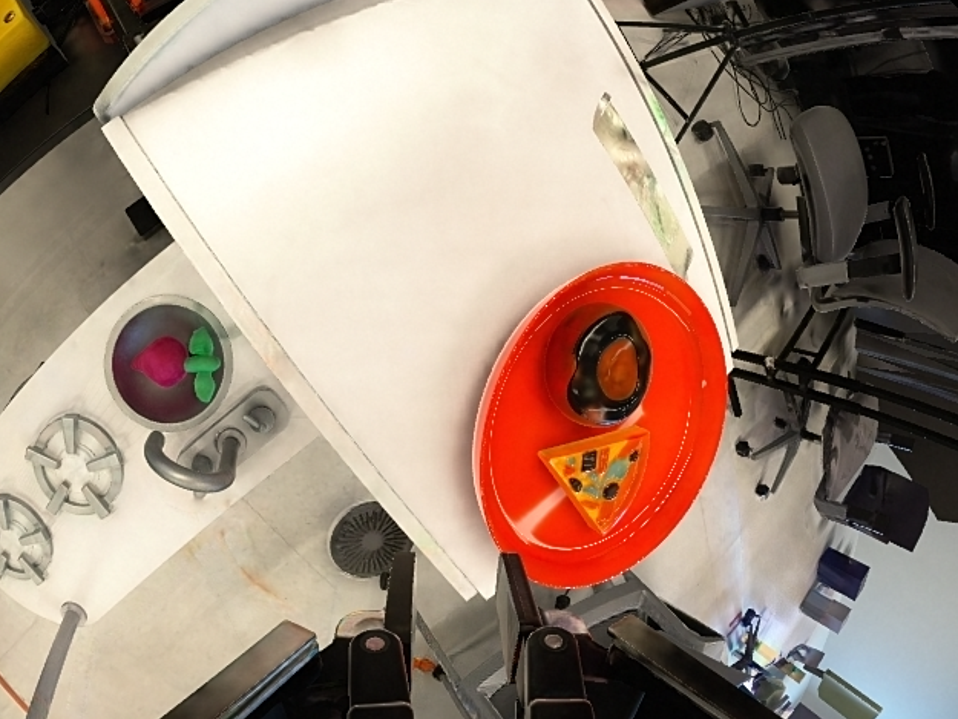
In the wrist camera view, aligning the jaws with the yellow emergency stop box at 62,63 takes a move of 238 millimeters left and 259 millimeters up.
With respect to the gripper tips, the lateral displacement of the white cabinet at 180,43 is 96 millimeters left.
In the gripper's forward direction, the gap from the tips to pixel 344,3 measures 60 millimeters.
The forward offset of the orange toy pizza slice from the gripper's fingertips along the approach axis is 95 millimeters.
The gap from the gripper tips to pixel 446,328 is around 107 millimeters.
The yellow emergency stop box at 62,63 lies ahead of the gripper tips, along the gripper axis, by 93 millimeters.
